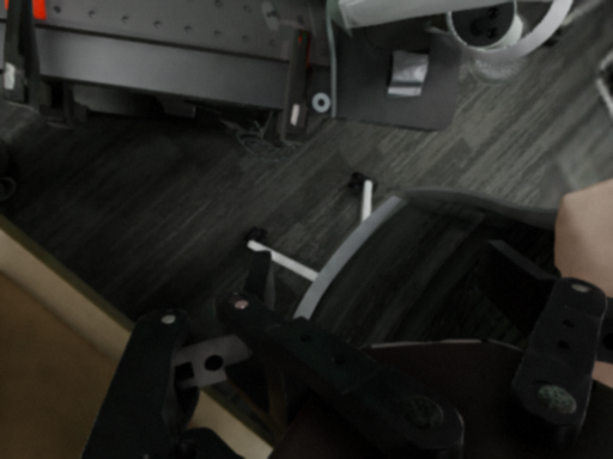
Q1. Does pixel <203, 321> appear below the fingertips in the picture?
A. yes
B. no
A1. A

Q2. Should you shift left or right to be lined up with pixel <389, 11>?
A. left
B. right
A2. B

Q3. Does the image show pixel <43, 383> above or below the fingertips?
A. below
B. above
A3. A

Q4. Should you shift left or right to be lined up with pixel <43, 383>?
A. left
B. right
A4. A

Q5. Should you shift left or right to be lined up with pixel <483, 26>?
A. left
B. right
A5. B

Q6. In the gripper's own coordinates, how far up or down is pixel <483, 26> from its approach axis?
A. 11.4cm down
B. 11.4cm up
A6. B

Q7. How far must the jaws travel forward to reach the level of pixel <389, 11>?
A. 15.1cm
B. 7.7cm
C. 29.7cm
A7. A

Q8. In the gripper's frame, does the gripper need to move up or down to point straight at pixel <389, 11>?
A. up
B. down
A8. A

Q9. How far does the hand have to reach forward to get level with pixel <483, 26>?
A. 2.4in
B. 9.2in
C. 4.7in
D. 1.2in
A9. B

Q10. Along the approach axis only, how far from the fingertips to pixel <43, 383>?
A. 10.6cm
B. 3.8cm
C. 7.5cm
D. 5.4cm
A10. A

